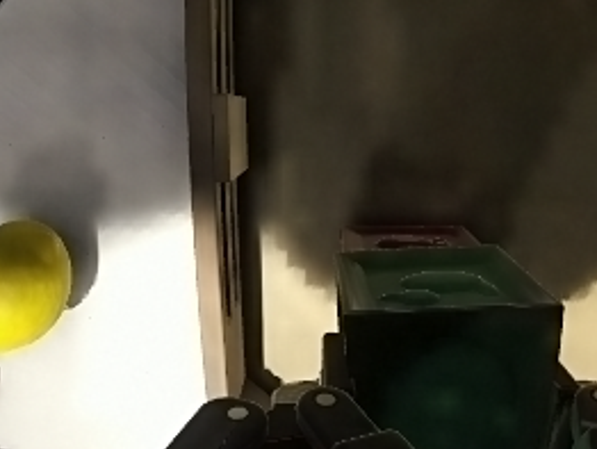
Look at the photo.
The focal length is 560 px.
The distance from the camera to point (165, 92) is 23.7 cm.
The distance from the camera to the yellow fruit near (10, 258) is 20.4 cm.
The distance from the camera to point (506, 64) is 22.5 cm.
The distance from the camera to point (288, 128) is 23.3 cm.
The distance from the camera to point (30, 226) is 21.8 cm.
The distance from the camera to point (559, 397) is 12.1 cm.
